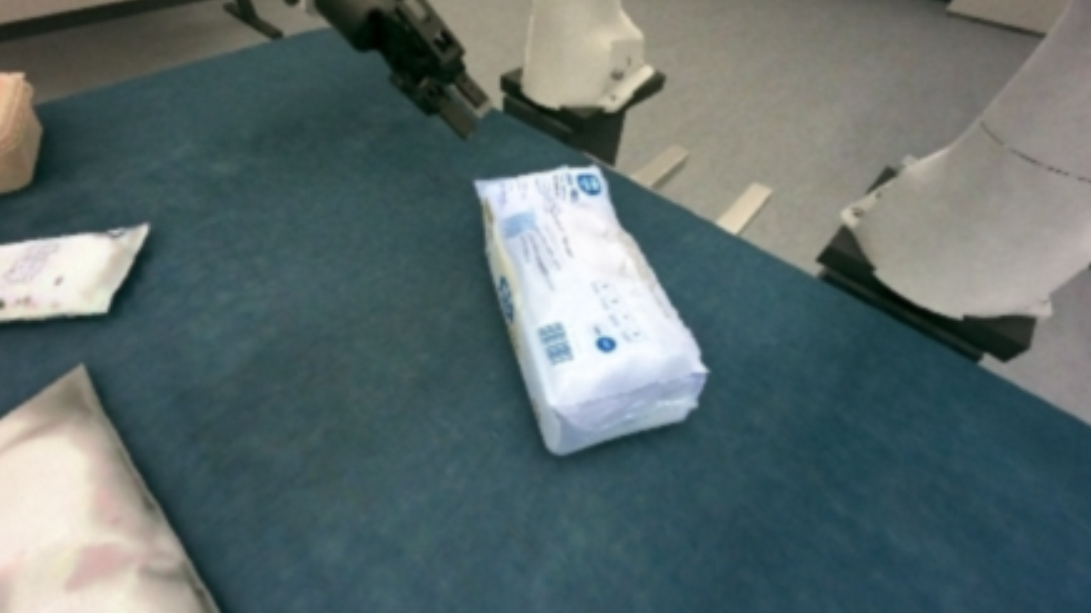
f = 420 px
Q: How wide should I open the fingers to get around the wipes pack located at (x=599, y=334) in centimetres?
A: 11.1 cm.
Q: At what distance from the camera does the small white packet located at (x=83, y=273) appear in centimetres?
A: 37.4 cm.
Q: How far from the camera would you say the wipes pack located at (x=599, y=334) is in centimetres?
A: 26.6 cm.
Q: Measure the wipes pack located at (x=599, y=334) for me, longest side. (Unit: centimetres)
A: 21.6 cm.
